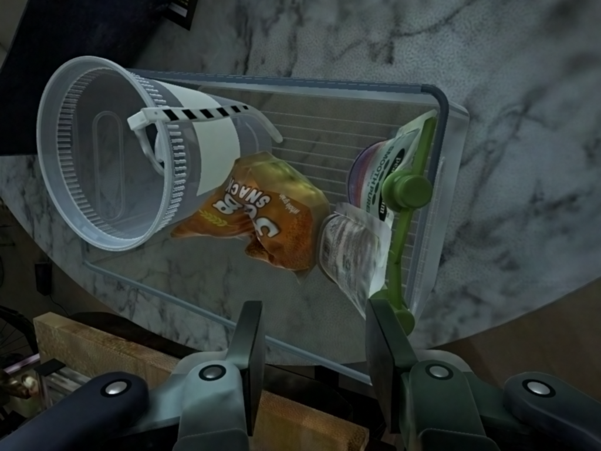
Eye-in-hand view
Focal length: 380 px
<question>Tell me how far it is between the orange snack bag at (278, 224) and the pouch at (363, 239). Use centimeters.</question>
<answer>That's roughly 7.0 cm.</answer>
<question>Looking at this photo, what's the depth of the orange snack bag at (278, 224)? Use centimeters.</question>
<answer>Estimated at 26.6 cm.</answer>
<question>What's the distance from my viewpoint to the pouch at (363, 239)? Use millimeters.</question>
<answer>Estimated at 219 mm.</answer>
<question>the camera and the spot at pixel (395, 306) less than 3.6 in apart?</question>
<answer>no</answer>
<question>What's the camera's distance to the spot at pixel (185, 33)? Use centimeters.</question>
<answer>Approximately 36.4 cm.</answer>
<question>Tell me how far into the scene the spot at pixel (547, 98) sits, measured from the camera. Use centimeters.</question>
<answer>Estimated at 24.4 cm.</answer>
